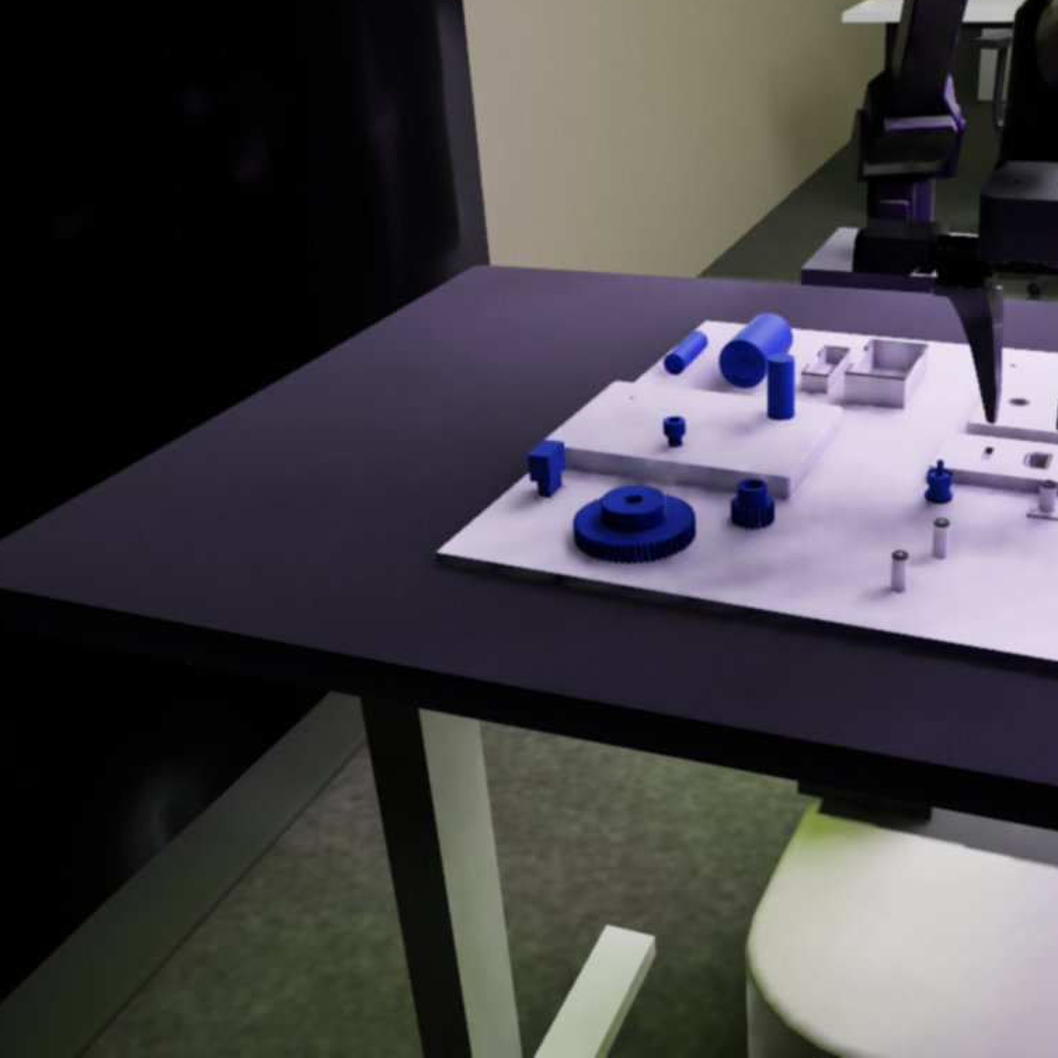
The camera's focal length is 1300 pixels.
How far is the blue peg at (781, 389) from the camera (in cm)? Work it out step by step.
True size: about 3.9 cm
Opposite edges: (781, 353), (781, 420)
Apparent size = 420 - 353 = 67 px
Distance from the camera = focal length * true size / apparent size = 1300 * 3.9 / 67 = 75.7 cm
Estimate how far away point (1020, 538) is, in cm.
65.0
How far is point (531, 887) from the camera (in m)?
1.68
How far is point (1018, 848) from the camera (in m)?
1.29
